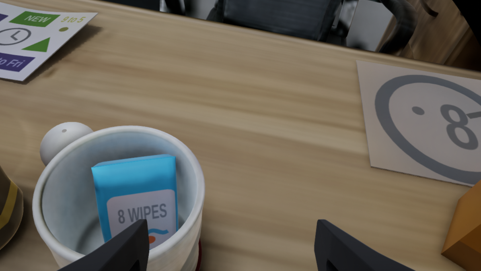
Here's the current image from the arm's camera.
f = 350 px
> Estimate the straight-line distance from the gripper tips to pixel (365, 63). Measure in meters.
0.40
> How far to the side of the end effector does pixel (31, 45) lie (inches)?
left 9
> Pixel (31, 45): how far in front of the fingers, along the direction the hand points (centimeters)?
31
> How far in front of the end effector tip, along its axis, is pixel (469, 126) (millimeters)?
263
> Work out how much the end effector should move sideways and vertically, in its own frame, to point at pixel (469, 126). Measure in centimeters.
right 28 / down 7
